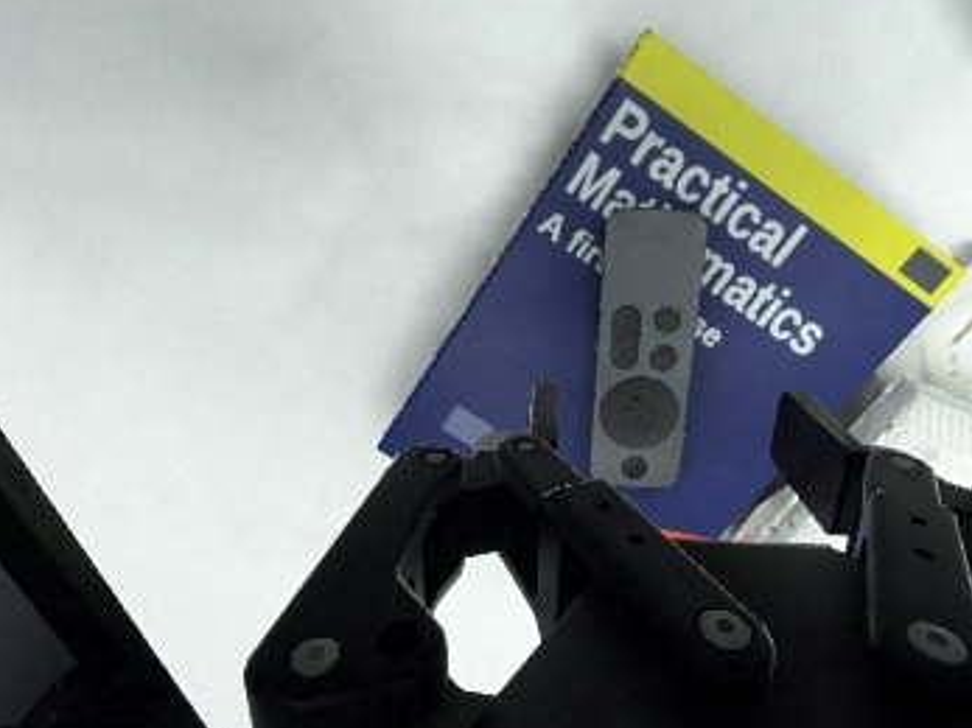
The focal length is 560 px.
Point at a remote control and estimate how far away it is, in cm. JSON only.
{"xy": [654, 393], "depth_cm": 27.3}
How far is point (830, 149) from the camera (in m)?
0.287
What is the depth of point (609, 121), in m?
0.245
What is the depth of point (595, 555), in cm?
8.3
